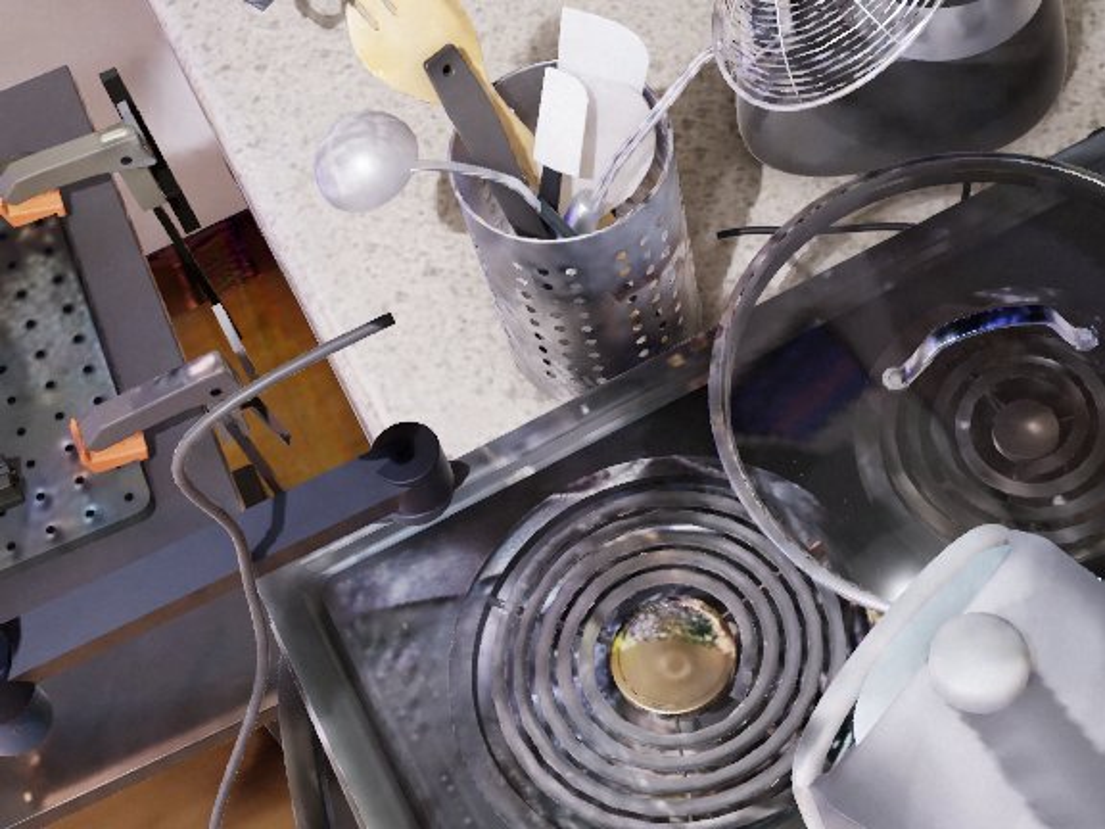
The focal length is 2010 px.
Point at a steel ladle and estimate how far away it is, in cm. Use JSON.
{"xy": [380, 152], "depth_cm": 102.6}
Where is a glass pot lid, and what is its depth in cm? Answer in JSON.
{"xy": [948, 390], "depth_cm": 104.7}
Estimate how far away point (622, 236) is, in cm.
104.2
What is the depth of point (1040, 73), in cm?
121.5
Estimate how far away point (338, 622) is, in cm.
107.9
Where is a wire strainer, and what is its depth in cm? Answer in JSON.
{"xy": [580, 208], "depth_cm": 111.1}
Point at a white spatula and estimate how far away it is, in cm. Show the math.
Pixel: (576, 58)
Endpoints: (560, 40), (648, 60)
Apparent span = √((648 − 560)² + (60 − 40)²) = 90 px
Real span ≈ 4.7 cm
Distance from the camera = focal length × real span ÷ apparent span = 2010 × 4.7 ÷ 90 = 105.0 cm
